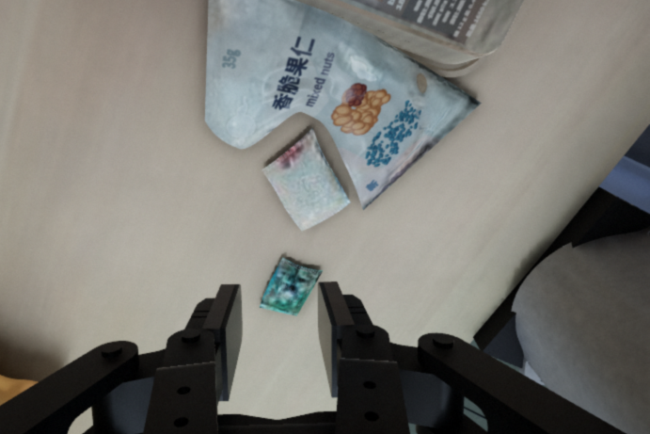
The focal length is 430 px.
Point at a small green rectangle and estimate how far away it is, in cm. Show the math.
Location: (289, 287)
Edge pixels: (270, 278), (307, 297)
Span in pixels = √((307 - 270)² + (297 - 278)²) = 42 px
Physical span ≈ 3.6 cm
Distance from the camera = focal length × physical span / span in pixels = 430 × 3.6 / 42 = 36.9 cm
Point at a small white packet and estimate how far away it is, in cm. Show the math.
Location: (309, 207)
Edge pixels: (280, 198), (330, 167)
Span in pixels = √((330 - 280)² + (198 - 167)²) = 59 px
Physical span ≈ 4.5 cm
Distance from the camera = focal length × physical span / span in pixels = 430 × 4.5 / 59 = 32.8 cm
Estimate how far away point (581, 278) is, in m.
0.33
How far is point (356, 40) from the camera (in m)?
0.27
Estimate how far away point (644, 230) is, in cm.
33.6
